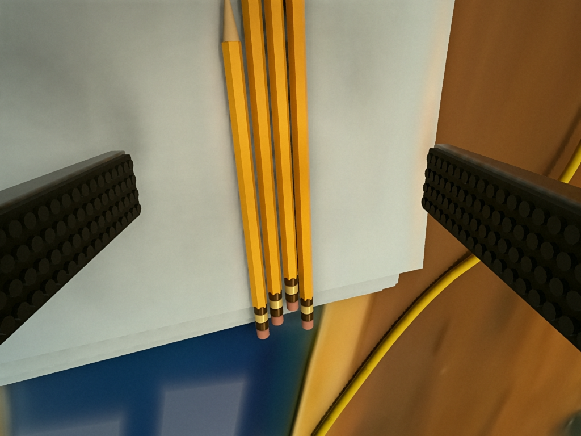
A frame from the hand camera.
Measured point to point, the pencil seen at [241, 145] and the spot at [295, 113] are 28 millimetres apart.
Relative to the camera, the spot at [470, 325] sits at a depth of 278 millimetres.
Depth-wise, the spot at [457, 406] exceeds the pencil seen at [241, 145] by 160 millimetres.
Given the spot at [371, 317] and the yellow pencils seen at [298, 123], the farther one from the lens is the spot at [371, 317].
